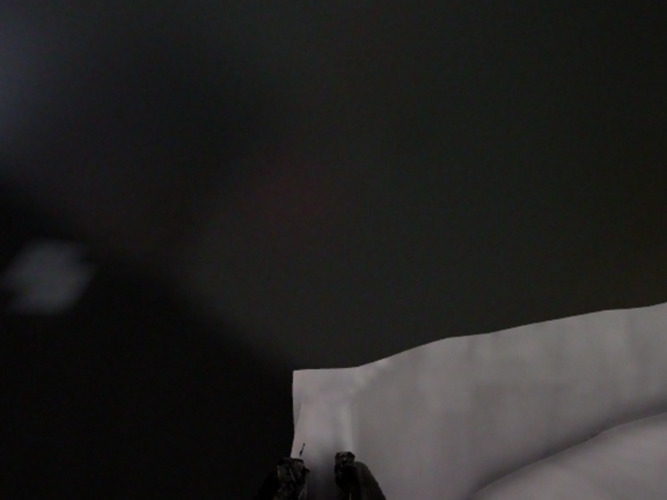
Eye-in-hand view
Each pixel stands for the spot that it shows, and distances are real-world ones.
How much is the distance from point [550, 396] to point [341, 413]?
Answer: 54mm.
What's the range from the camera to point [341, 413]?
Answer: 98mm.
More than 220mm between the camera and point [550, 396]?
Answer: No.
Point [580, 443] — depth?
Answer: 140mm.
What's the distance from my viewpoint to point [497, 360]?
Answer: 120mm.
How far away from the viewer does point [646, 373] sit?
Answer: 132mm.
